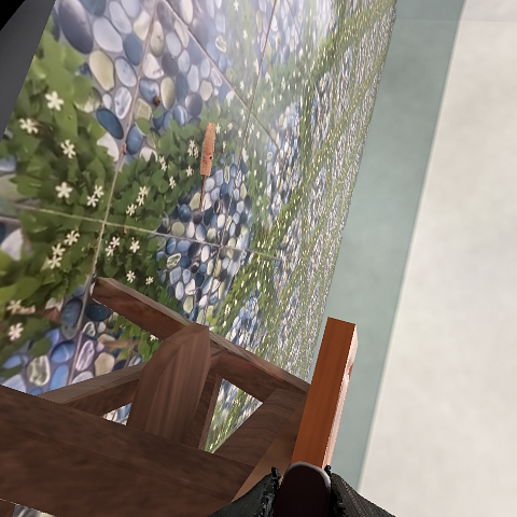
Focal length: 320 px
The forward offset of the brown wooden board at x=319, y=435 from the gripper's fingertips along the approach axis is 79 millimetres.
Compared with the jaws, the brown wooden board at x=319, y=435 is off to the right.
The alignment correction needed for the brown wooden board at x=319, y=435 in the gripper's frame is 11 millimetres to the right and 21 millimetres down.
